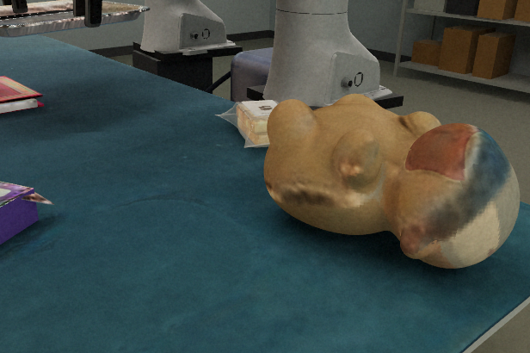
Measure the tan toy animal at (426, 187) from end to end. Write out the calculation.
Physical size ≈ 20.6 cm
Endpoints: (270, 144), (517, 213)
Apparent size = √((517 − 270)² + (213 − 144)²) = 256 px
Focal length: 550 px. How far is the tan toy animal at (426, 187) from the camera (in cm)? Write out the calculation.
Distance from the camera = focal length × physical size / apparent size = 550 × 20.6 / 256 = 44.3 cm
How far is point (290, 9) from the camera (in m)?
0.82
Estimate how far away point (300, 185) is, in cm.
46.3
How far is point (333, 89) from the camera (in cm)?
85.2
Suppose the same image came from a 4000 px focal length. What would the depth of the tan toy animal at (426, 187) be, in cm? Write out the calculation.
Distance from the camera = focal length × physical size / apparent size = 4000 × 20.6 / 256 = 321.9 cm
